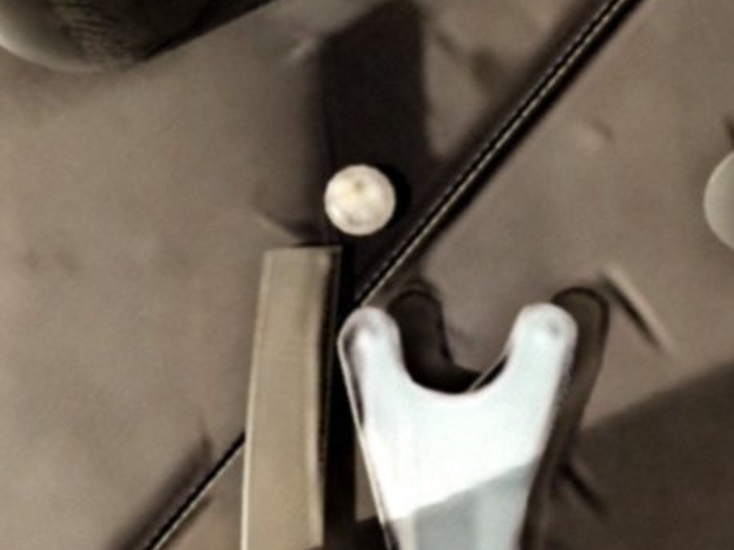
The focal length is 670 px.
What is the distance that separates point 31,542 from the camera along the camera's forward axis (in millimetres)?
113

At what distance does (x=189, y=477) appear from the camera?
0.120m

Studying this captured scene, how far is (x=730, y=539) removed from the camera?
132 millimetres

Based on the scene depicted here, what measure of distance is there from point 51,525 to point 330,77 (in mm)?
103

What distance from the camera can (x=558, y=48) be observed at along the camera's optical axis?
0.481 feet

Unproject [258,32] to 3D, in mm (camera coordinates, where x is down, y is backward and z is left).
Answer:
(-46, -139, 23)

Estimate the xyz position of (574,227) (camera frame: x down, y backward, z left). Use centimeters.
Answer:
(-0.7, -14.0, -3.8)

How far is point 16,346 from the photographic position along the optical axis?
0.120m

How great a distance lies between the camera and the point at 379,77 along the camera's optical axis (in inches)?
5.53

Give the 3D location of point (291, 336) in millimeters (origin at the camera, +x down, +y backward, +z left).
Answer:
(12, -123, 15)

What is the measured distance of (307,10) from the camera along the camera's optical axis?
0.141 metres

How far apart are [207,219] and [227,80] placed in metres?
0.028

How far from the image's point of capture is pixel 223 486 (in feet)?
0.395

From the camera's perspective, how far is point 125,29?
0.122 m
